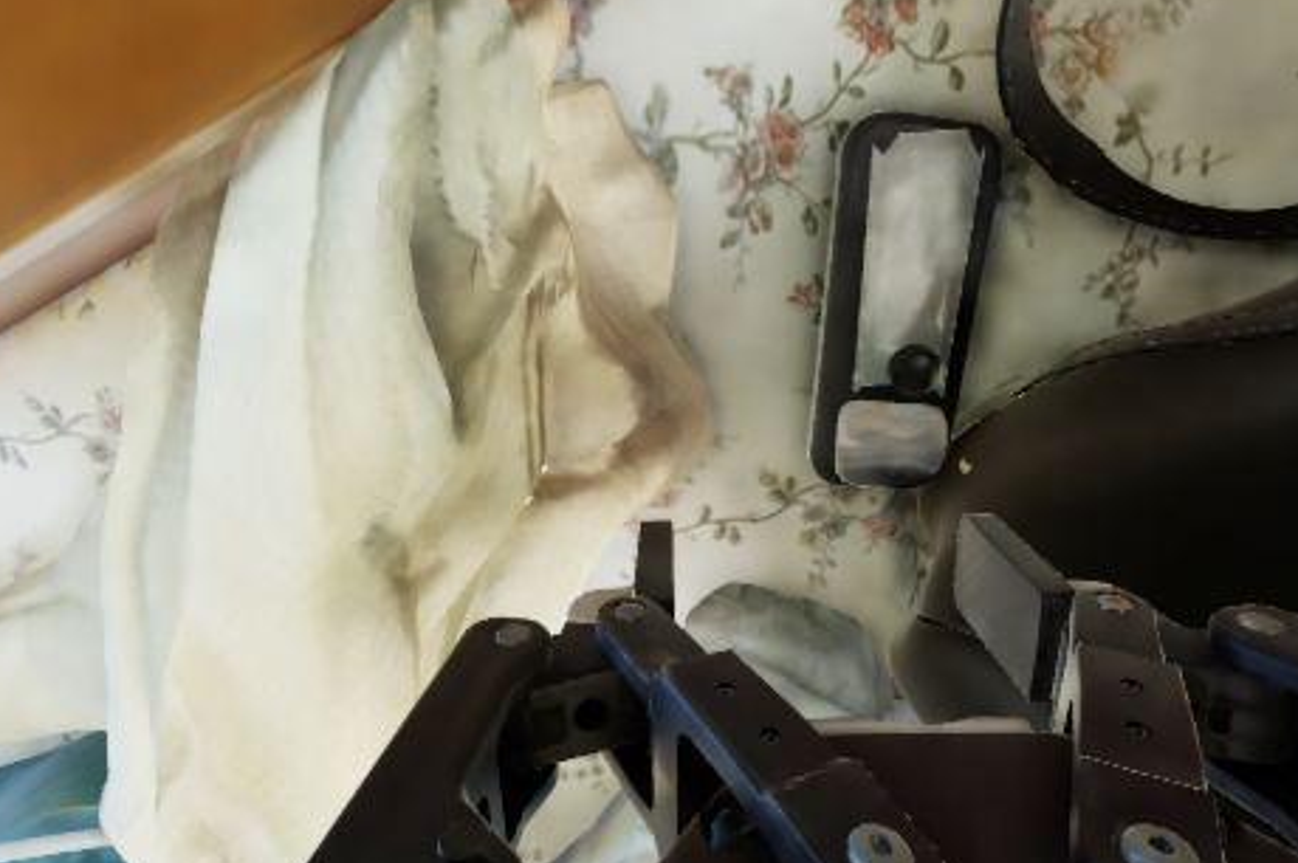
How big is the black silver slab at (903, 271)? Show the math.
Actual size ≈ 13.9 cm
Edges: (873, 487), (926, 116)
Apparent size = √((926 - 873)² + (487 - 116)²) = 375 px
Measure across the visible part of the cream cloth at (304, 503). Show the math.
Actual size ≈ 26.1 cm
Edges: (107, 767), (611, 96)
Apparent size = √((611 - 107)² + (767 - 96)²) = 839 px
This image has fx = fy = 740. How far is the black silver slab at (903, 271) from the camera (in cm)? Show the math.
Distance = focal length × actual size / apparent size = 740 × 13.9 / 375 = 27.4 cm
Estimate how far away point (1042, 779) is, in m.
0.086
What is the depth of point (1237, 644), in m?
0.108
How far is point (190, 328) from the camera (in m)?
0.192
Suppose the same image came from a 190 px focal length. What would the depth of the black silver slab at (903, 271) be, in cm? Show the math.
Distance = focal length × actual size / apparent size = 190 × 13.9 / 375 = 7.0 cm
